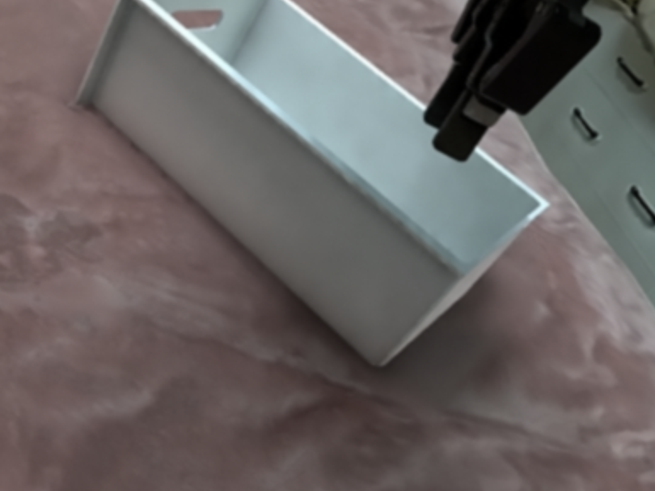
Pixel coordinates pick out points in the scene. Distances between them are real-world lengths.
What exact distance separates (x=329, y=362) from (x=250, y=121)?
158 mm

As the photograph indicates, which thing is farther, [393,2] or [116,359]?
[393,2]

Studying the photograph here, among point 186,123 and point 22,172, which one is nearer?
point 22,172

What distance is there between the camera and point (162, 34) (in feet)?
1.718

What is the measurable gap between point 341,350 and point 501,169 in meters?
0.199

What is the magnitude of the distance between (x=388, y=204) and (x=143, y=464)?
0.654ft

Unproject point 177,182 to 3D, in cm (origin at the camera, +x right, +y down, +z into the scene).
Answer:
(-10.4, -4.4, 55.5)

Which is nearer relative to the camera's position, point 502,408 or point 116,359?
point 116,359

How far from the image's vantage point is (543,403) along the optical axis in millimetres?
564

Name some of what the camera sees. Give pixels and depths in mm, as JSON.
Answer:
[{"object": "white storage box", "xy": [381, 233], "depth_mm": 482}]

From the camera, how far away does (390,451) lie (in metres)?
0.447

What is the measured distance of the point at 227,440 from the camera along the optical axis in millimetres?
404

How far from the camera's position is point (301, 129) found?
1.600 ft

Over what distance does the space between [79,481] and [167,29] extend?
30.2 centimetres

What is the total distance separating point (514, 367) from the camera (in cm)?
56.9

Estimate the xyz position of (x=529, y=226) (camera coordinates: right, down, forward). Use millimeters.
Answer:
(189, -18, 761)

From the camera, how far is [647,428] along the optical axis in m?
0.615

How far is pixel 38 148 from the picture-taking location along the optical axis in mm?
499
